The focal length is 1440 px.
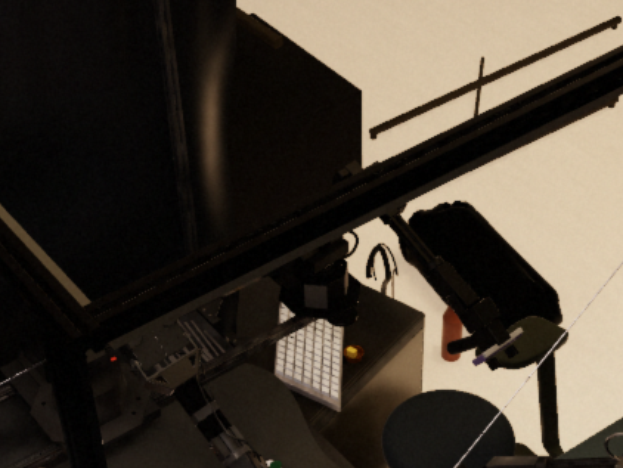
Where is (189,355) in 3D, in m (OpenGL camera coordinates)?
(-0.188, -0.186, -2.207)

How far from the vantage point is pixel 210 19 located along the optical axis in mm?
2484

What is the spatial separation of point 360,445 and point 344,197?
2202 mm

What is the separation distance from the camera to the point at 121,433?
8.151ft

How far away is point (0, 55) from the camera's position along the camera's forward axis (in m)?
2.255

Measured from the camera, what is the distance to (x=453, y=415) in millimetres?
2944

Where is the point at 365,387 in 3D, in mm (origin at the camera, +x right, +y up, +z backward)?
(113, -322, -3017)

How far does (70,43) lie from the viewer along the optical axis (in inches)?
90.81

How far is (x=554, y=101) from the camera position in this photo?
104.7cm

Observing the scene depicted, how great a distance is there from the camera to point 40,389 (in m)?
2.569

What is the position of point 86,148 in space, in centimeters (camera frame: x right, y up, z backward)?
(-38.2, 14.5, -244.0)

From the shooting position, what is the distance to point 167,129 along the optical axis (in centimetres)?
252.3

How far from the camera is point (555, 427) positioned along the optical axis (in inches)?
116.89

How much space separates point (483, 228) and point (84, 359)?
9.880ft
